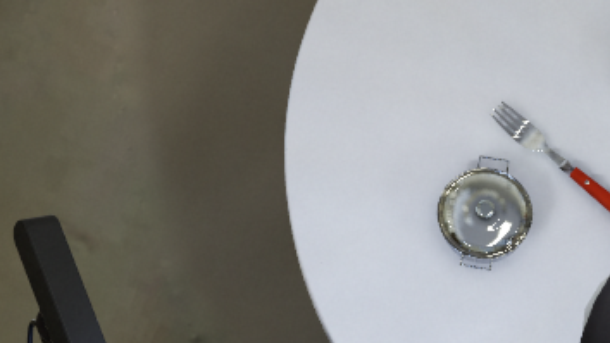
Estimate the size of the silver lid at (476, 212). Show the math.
True size ~ 9.4 cm
Endpoints: (439, 212), (530, 212)
Size in the image = 530 - 439 = 91 px
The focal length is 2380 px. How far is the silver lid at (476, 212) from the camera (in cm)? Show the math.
Distance from the camera = focal length * true size / size in the image = 2380 * 9.4 / 91 = 245.8 cm
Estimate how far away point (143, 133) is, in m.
3.324
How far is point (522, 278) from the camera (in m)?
2.497
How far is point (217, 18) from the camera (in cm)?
338.4
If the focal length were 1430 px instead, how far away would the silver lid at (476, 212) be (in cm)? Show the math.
Distance from the camera = focal length * true size / size in the image = 1430 * 9.4 / 91 = 147.7 cm
